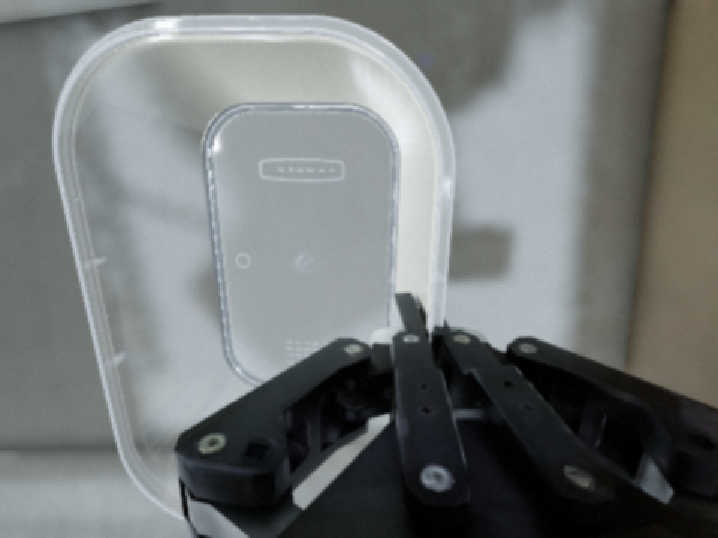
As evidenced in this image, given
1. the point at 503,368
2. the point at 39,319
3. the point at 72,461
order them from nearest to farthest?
the point at 503,368 → the point at 39,319 → the point at 72,461

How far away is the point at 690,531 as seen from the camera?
7.2 cm

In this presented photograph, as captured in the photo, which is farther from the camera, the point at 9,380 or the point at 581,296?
the point at 9,380

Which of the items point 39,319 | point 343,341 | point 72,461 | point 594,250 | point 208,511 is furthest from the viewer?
point 72,461

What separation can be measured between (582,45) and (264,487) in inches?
8.14

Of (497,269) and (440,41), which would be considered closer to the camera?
(440,41)

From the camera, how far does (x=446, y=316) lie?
0.227 metres

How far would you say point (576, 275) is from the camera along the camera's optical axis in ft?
0.703

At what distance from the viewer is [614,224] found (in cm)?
20.5

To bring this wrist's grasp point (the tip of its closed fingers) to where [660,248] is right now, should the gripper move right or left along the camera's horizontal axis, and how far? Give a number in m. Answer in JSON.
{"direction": "right", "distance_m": 0.116}

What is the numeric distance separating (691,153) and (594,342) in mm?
104

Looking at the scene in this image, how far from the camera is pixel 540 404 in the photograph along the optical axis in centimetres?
9.2

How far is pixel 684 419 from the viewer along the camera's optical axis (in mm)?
94

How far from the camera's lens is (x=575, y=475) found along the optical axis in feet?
0.242

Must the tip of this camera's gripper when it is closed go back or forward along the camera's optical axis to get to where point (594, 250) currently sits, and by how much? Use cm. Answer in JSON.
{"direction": "forward", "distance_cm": 3.5}

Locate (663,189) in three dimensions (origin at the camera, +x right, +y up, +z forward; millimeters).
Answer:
(136, 36, 187)

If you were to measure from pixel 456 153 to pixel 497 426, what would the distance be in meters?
0.141

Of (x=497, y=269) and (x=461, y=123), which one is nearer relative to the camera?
(x=461, y=123)

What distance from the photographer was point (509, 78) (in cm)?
18.8

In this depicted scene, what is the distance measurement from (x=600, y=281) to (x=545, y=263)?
0.030 metres

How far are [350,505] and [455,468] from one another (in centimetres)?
2.0

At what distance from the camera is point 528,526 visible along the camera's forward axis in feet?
0.232

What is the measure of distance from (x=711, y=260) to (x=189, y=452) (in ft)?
0.622

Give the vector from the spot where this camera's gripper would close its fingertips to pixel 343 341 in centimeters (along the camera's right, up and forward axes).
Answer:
(-2.6, -0.3, -4.8)

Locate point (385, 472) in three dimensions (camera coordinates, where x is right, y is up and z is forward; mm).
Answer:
(5, -40, 82)

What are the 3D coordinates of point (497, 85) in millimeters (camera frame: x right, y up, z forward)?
(63, 83, 189)

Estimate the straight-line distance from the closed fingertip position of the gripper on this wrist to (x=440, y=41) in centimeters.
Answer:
12.1
